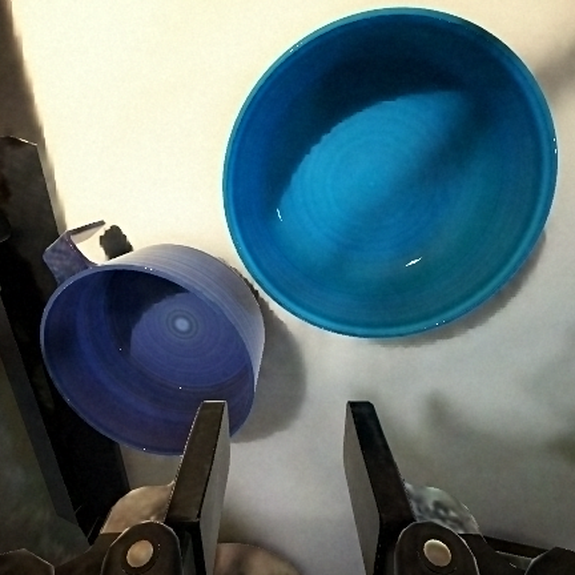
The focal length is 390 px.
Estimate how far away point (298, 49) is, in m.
0.129
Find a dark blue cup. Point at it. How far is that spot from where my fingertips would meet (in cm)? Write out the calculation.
Where the fingertips would meet: pixel (284, 427), depth ≈ 11.0 cm
Dark blue cup: pixel (173, 321), depth ≈ 22.8 cm
Ahead = object depth - fingertip depth = 22.8 - 11.0 = 11.8 cm
Right of the fingertips ≈ -6.3 cm
Down from the fingertips ≈ -1.9 cm
Straight-line distance = sqrt(ahead^2 + right^2 + down^2) = sqrt(11.8^2 + (-6.3)^2 + (-1.9)^2) = 13.5 cm
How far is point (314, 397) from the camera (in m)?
0.237
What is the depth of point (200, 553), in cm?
7.4
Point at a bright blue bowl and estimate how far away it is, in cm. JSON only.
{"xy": [417, 164], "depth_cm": 17.1}
